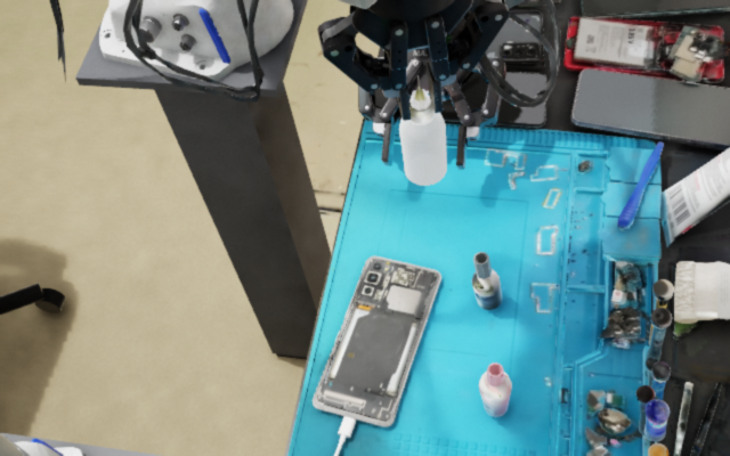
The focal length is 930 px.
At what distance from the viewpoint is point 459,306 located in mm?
848

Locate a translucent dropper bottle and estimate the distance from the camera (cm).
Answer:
(415, 149), 74.3 cm

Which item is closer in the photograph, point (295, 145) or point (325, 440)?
point (325, 440)

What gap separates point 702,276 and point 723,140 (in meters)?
0.162

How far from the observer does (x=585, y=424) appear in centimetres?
77.3

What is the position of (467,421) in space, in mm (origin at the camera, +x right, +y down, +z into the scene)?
(86, 163, 786)

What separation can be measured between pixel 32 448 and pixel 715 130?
68.3 centimetres

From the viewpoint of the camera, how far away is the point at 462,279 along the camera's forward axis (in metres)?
0.863

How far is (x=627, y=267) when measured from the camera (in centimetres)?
84.5

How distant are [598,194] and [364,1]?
1.455 ft

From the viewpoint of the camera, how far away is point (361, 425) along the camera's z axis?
79.5cm

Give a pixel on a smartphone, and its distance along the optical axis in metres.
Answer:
(702,111), 0.931 metres

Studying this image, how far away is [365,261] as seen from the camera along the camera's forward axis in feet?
2.908

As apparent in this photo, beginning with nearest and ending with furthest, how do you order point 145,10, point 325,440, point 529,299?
1. point 325,440
2. point 529,299
3. point 145,10

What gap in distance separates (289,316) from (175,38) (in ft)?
2.121

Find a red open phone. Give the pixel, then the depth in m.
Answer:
(665, 41), 0.988 m

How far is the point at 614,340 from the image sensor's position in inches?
31.82

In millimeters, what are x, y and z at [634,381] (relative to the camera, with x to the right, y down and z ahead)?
(228, 129, 789)

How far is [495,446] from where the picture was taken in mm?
771

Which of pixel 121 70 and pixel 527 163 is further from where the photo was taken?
pixel 121 70
